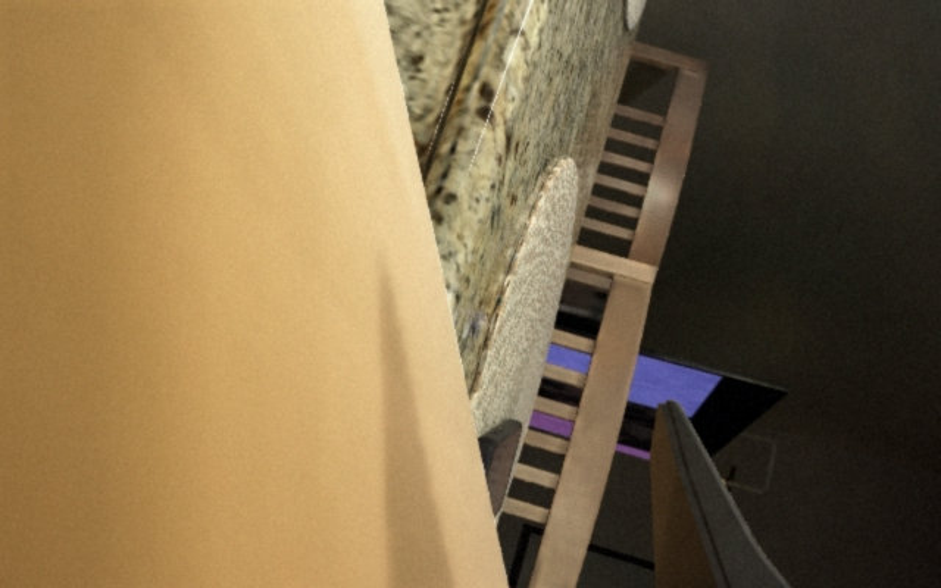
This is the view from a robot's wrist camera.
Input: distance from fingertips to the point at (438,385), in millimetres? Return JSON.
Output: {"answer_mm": 101}
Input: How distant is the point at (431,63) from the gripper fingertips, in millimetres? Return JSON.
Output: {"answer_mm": 362}
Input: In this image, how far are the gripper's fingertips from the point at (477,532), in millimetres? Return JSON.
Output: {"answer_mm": 119}
